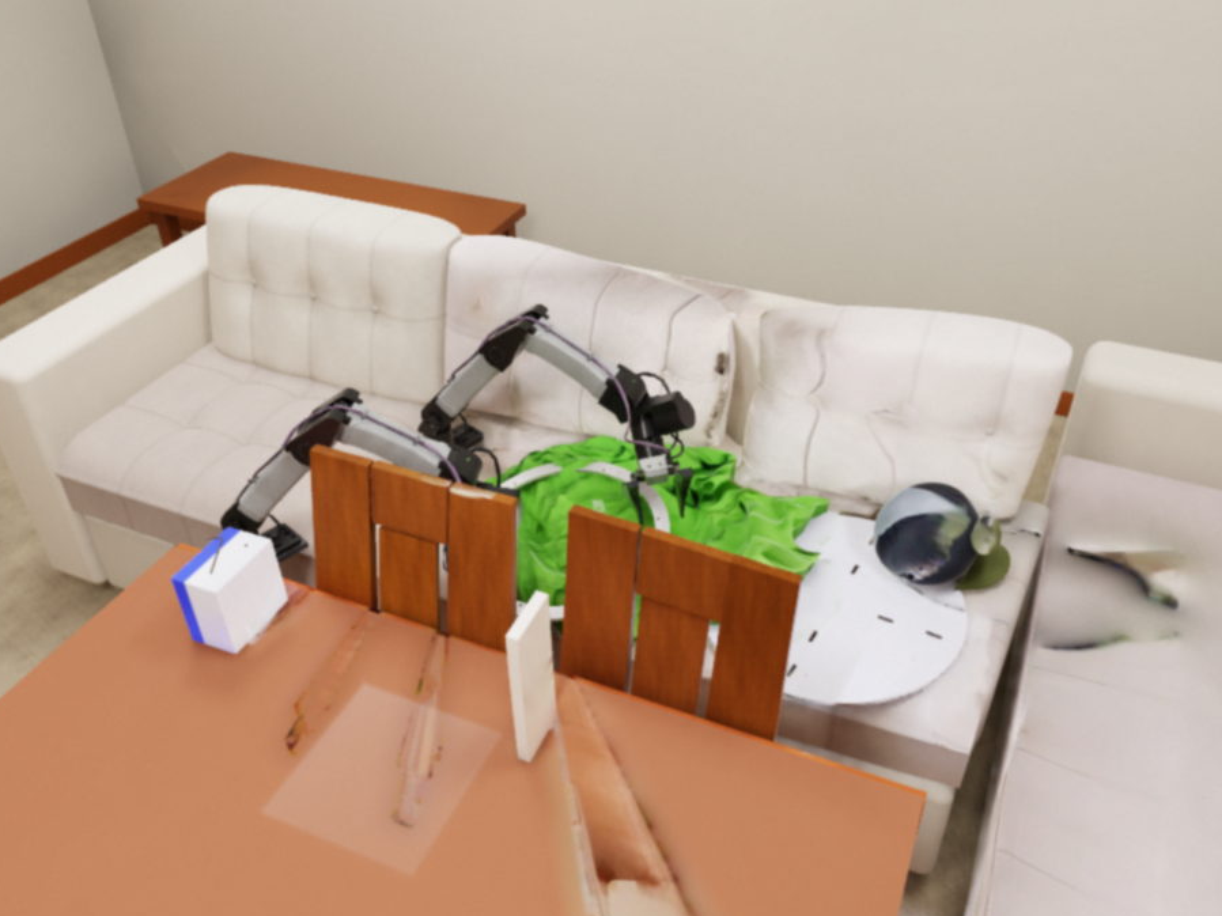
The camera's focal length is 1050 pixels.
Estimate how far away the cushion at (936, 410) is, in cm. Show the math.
Physical size ≈ 55.6 cm
Edges: (757, 385), (1049, 426)
Size in pixels = sqrt((1049 - 757)^2 + (426 - 385)^2) = 295 px
Depth = focal length * physical size / size in pixels = 1050 * 55.6 / 295 = 197.9 cm
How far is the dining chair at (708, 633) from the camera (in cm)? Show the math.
Physical size ≈ 32.5 cm
Edges: (565, 587), (789, 659)
Size in pixels = sqrt((789 - 565)^2 + (659 - 587)^2) = 235 px
Depth = focal length * physical size / size in pixels = 1050 * 32.5 / 235 = 145.2 cm
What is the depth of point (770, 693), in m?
1.387
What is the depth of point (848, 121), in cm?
294.3
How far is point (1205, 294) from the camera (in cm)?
281.6
